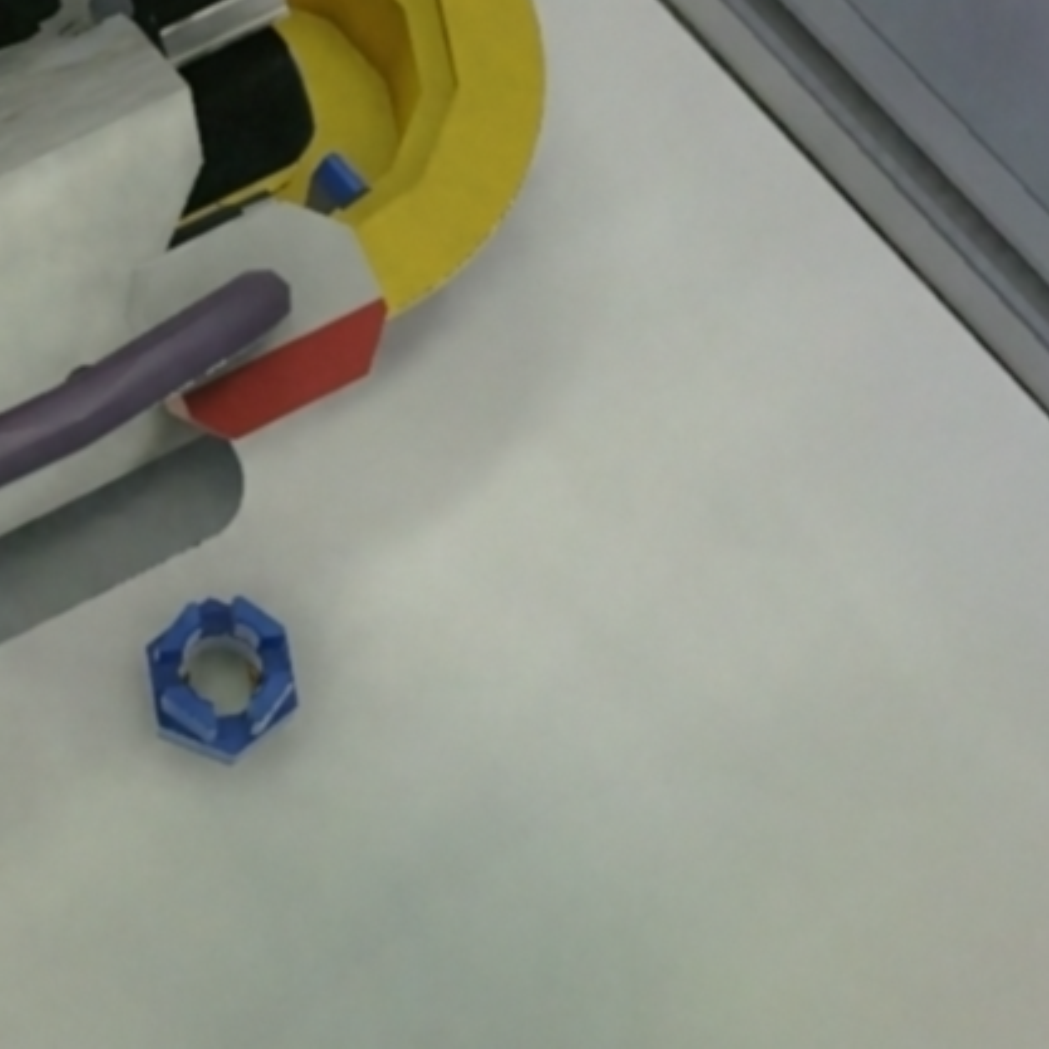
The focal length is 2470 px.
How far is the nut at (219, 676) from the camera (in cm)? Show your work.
Actual span ~ 3.4 cm
Opposite edges: (206, 598), (235, 764)
Span in pixels = sqrt((235 - 206)**2 + (764 - 598)**2) = 169 px
Depth = focal length * actual span / span in pixels = 2470 * 3.4 / 169 = 49.7 cm
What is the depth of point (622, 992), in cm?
49.4
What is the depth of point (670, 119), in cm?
56.5
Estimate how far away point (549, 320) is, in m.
0.546
